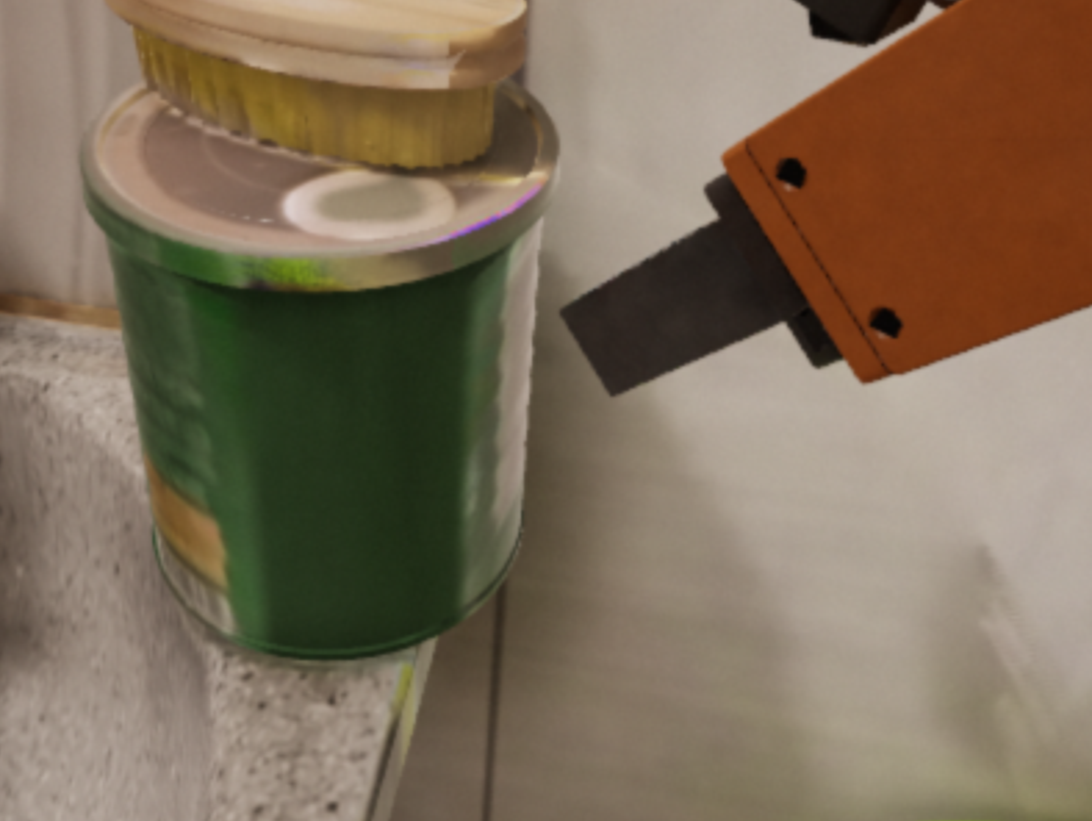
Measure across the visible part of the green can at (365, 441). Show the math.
True size ≈ 11.4 cm
Endpoints: (141, 452), (526, 434)
Size in pixels = √((526 - 141)² + (452 - 434)²) = 385 px
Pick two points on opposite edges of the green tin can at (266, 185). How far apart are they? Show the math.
True size ≈ 12.2 cm
Endpoints: (83, 187), (556, 183)
Size in pixels = √((556 - 83)² + (187 - 183)²) = 473 px
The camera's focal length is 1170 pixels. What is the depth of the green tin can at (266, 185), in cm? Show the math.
Distance = focal length · true size / size in pixels = 1170 · 12.2 / 473 = 30.2 cm
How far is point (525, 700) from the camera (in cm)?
58.1
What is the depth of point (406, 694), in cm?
35.2
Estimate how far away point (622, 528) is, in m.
0.507
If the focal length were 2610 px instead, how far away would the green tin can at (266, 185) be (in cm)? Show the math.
Distance = focal length · true size / size in pixels = 2610 · 12.2 / 473 = 67.3 cm
